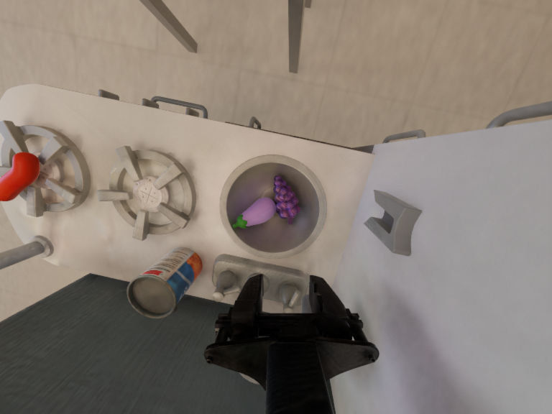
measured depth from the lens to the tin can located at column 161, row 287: 9.9 inches
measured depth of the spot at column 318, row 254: 12.0 inches
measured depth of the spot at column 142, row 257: 13.0 inches
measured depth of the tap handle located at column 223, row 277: 11.3 inches
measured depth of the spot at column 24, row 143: 10.9 inches
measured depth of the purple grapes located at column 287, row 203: 12.0 inches
